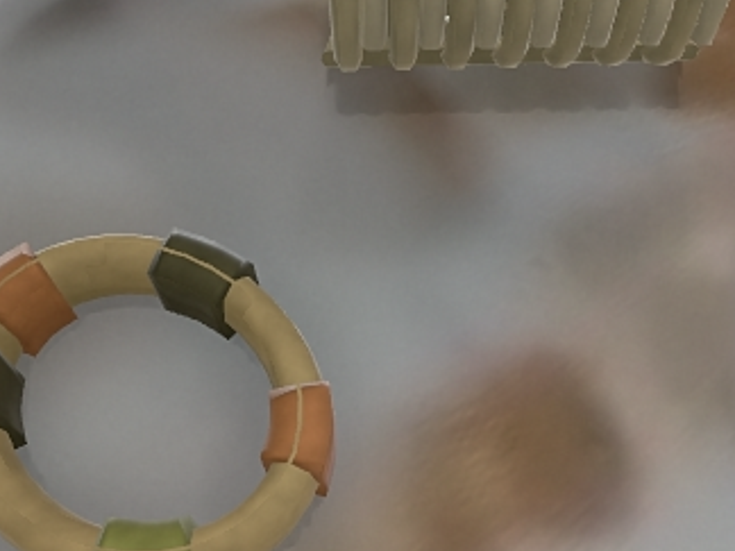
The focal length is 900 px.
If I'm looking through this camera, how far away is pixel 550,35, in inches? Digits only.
3.2

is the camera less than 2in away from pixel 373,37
no

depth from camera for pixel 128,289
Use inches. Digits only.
3.2

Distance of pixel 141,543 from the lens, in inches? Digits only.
2.6

